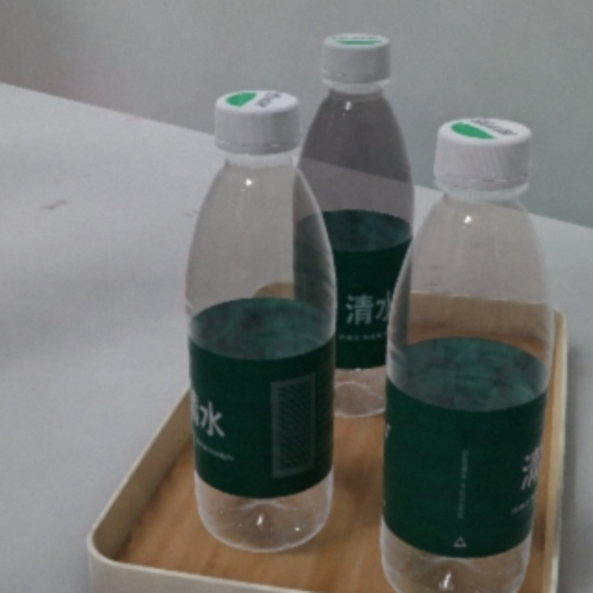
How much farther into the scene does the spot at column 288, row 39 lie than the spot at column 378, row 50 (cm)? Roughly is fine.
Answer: 67
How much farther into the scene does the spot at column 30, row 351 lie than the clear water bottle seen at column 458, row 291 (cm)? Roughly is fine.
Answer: 28
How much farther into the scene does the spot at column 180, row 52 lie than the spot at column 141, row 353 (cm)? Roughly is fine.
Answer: 64
